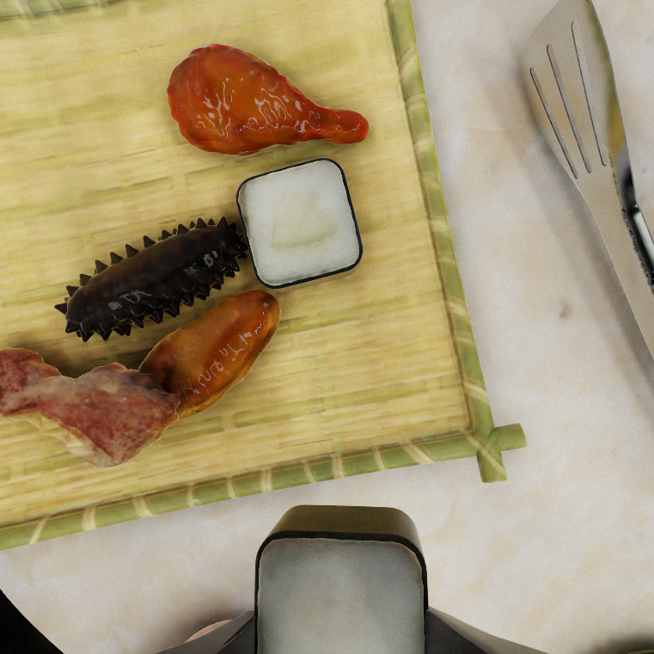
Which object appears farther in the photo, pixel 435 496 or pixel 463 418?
pixel 435 496

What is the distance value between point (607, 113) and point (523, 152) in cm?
3.9

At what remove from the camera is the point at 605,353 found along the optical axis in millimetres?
181

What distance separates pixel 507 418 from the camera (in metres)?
0.18

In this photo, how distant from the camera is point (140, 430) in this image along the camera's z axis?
139 millimetres

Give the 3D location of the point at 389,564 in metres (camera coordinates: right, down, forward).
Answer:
(0.015, 0.056, 0.097)

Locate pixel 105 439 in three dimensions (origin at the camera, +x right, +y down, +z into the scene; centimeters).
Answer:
(-7.5, 3.8, 14.0)

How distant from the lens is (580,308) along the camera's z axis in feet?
0.59

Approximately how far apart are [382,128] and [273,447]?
138mm

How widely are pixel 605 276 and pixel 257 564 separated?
0.18m

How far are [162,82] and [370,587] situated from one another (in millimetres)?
193

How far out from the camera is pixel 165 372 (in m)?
0.15

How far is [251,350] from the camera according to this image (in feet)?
0.51

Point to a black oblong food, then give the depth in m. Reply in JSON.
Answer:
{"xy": [122, 282], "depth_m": 0.150}

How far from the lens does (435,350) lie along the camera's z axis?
16.5cm

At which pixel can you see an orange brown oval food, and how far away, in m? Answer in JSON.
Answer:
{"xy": [190, 375], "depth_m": 0.153}

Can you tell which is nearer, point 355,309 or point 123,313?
point 123,313

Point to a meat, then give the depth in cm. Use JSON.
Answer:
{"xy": [132, 400], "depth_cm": 13.7}

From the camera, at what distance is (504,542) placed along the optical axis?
0.18 metres

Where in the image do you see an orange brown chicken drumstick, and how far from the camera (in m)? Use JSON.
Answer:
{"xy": [253, 97], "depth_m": 0.149}
